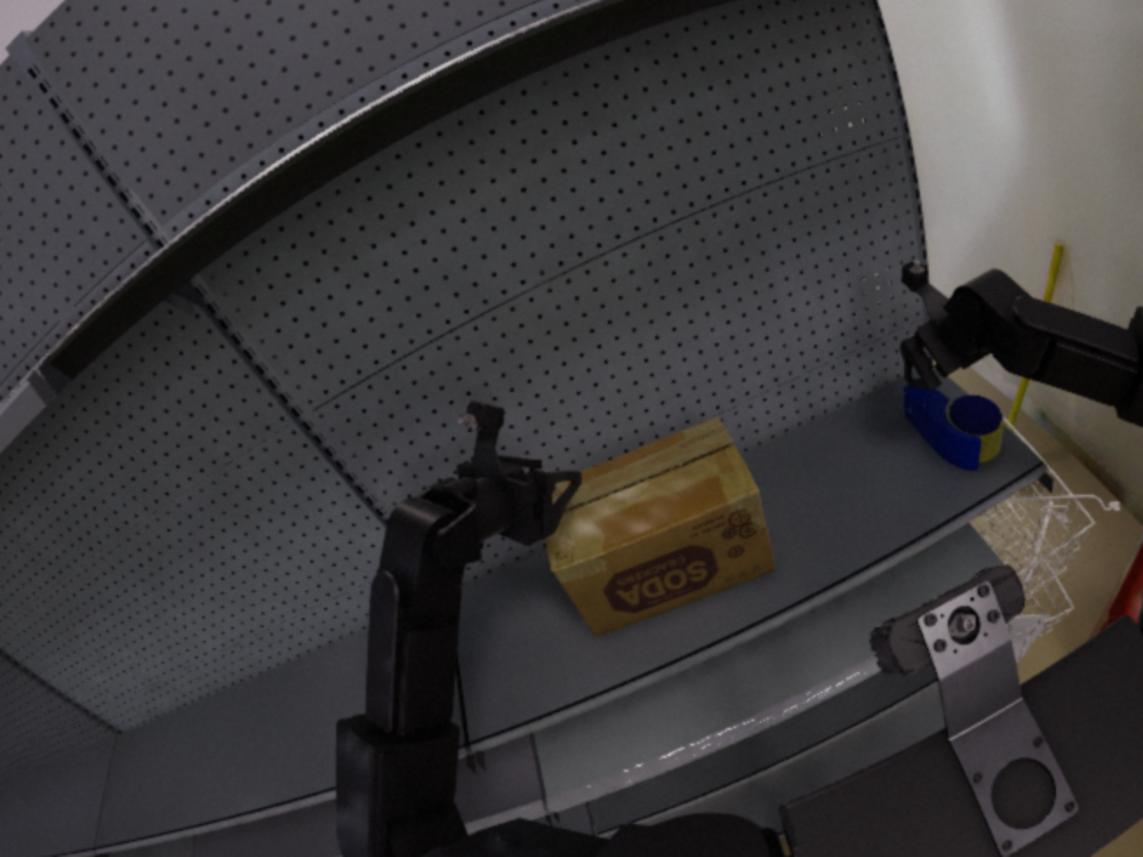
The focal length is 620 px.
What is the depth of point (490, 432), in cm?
57.9
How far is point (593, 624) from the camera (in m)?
0.789
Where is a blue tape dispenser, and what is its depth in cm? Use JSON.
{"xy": [971, 441], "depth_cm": 63.3}
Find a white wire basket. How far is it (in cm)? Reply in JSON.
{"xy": [1110, 506], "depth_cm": 79.4}
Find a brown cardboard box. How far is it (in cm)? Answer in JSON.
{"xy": [704, 502], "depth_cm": 66.7}
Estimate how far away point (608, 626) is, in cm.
79.4
